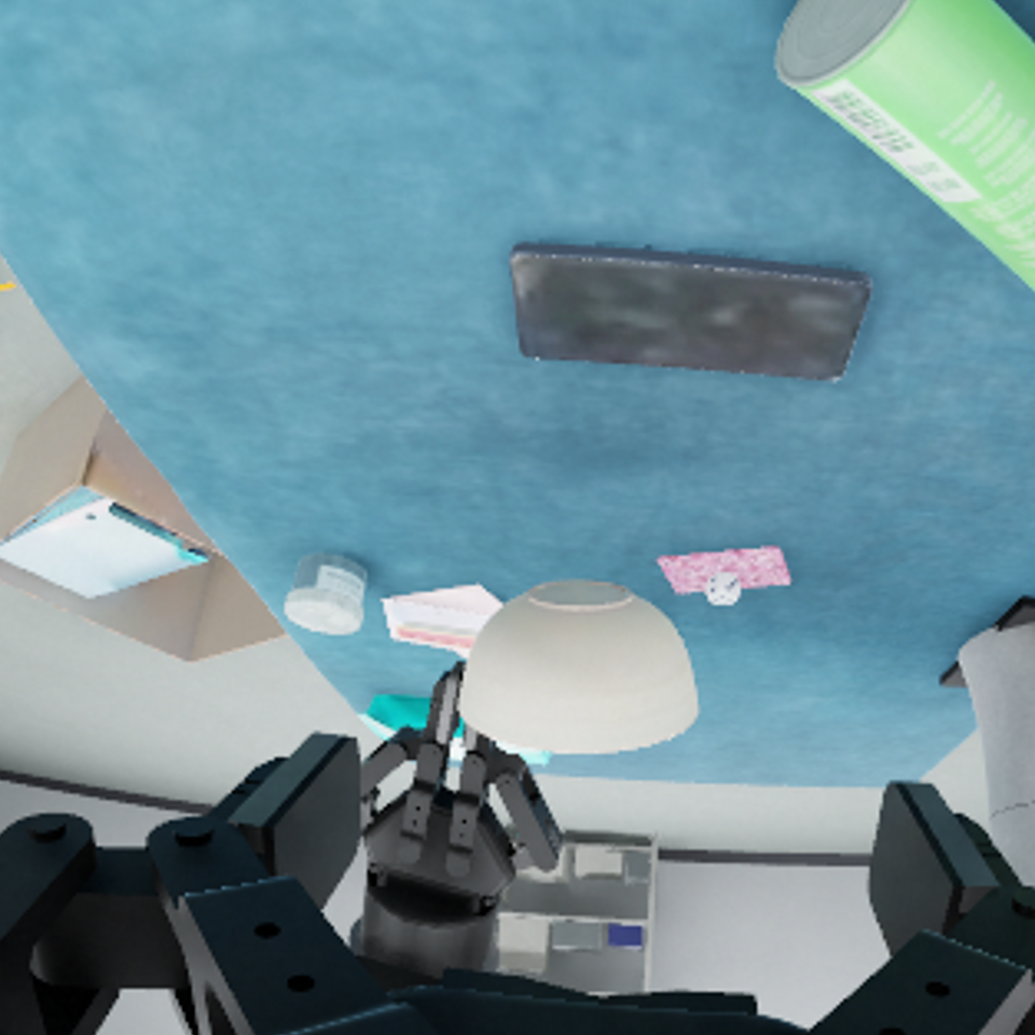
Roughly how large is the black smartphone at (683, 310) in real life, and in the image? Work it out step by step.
Physical size ≈ 15.6 cm
Opposite edges: (513, 298), (859, 324)
Size in pixels = √((859 − 513)² + (324 − 298)²) = 347 px
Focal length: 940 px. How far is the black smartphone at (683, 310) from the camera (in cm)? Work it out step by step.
Depth = focal length × physical size / size in pixels = 940 × 15.6 / 347 = 42.3 cm
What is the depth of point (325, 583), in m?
0.651
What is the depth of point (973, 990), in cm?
7.5
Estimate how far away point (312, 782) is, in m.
0.124
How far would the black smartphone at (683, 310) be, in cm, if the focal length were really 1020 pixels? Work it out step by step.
Depth = focal length × physical size / size in pixels = 1020 × 15.6 / 347 = 45.9 cm
